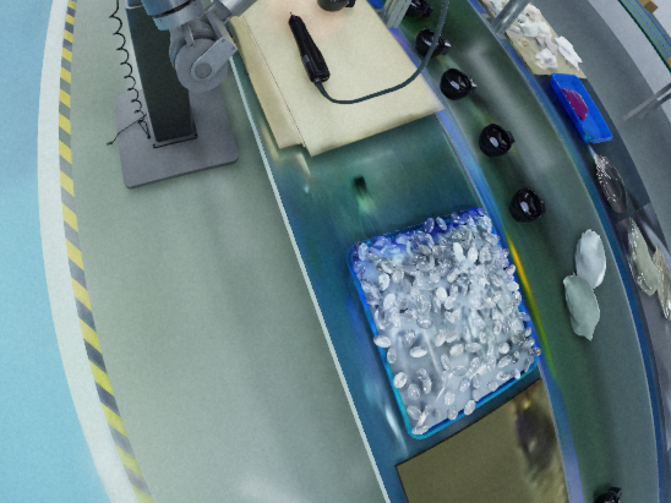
Along the optical axis, the spot at column 516, row 38 is offset behind the white wrapper at column 589, row 264 by 24 centimeters.
Along the camera's viewing axis, the blue bin at column 435, row 428 is 57 centimeters out.
As far as I can tell, the spot at column 441, row 398 is 57 centimeters from the camera.
